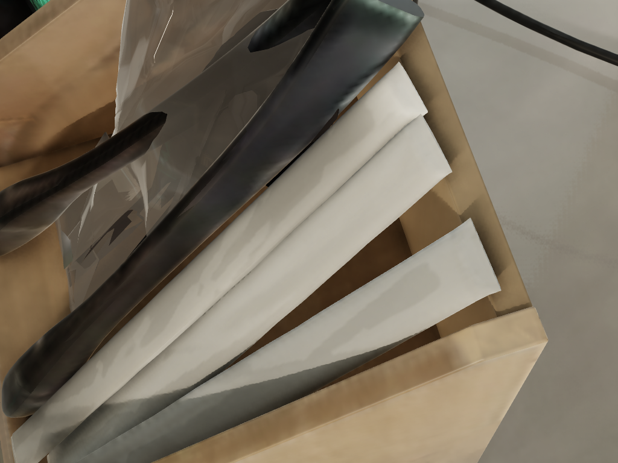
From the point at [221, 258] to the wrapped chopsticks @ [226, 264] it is 0.3 centimetres.
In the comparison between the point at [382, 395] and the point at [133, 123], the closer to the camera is the point at [382, 395].
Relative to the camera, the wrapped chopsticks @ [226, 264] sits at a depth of 26.6 centimetres.
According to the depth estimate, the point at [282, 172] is 26.5 centimetres from the camera.
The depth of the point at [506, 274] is 21.4 centimetres.
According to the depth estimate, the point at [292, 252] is 25.0 centimetres from the camera.
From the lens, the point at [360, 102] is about 23.7 centimetres away.
